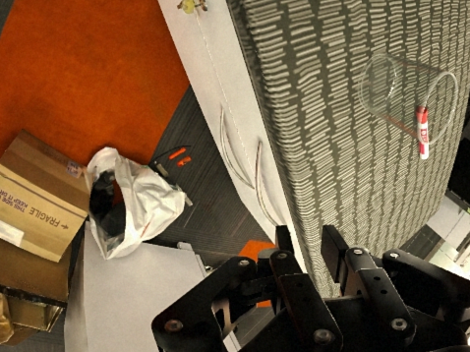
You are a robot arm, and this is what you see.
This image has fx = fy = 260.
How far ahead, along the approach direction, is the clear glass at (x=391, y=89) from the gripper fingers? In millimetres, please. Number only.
84
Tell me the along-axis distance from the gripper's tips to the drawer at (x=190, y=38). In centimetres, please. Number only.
31.5
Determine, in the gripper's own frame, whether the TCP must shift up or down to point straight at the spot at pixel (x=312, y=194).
down
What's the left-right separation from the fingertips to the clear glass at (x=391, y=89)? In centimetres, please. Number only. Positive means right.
10.3
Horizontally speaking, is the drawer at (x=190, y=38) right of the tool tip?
No
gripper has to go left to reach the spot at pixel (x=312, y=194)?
No
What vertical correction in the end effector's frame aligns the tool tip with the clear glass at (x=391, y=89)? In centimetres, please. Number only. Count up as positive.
10.9
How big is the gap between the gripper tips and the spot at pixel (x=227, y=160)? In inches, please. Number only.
14.9
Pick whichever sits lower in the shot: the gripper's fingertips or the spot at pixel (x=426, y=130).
The gripper's fingertips
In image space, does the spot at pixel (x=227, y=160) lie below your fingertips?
No
